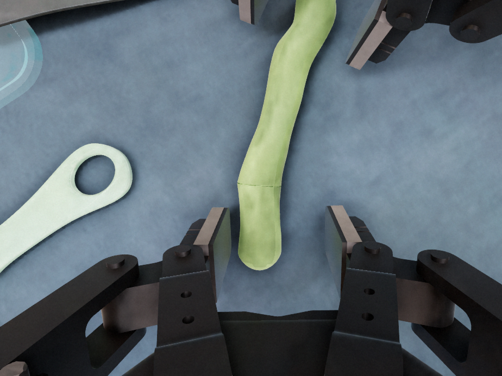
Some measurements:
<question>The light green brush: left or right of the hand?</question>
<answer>Left.</answer>
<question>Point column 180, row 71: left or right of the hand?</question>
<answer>Left.</answer>
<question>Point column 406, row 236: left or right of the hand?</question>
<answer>Right.</answer>
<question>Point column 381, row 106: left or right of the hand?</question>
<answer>Right.</answer>
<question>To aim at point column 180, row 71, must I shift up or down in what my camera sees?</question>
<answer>Up.</answer>
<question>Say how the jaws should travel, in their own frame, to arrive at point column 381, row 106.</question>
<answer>Right 48 millimetres, then up 50 millimetres, then forward 28 millimetres.</answer>
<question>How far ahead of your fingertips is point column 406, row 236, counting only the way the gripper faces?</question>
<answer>12 millimetres.</answer>
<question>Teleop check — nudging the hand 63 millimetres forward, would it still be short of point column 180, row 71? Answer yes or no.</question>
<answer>No.</answer>
